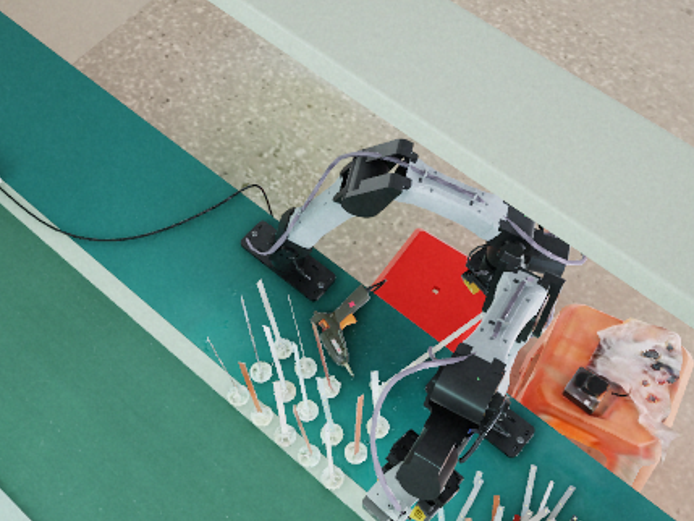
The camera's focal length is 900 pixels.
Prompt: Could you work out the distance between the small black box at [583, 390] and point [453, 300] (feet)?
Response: 1.1 feet.

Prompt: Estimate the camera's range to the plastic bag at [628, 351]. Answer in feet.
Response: 6.2 feet.

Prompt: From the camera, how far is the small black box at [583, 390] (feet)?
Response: 6.1 feet.

